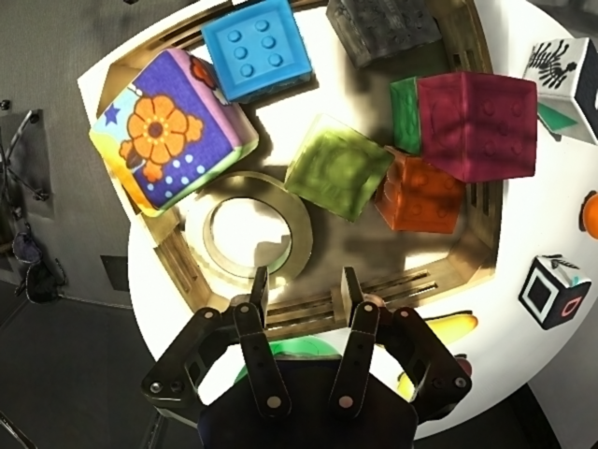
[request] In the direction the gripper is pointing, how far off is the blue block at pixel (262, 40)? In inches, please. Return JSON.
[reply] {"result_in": 0.7}
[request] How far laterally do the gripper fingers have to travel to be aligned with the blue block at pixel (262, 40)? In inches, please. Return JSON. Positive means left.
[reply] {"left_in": 1.0}
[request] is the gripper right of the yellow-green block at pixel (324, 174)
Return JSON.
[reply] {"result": false}
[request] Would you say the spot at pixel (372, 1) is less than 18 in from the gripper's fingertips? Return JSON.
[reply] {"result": true}
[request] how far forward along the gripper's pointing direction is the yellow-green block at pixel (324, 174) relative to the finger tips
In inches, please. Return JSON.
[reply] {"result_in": 0.7}
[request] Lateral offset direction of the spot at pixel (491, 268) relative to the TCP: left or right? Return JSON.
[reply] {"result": "right"}
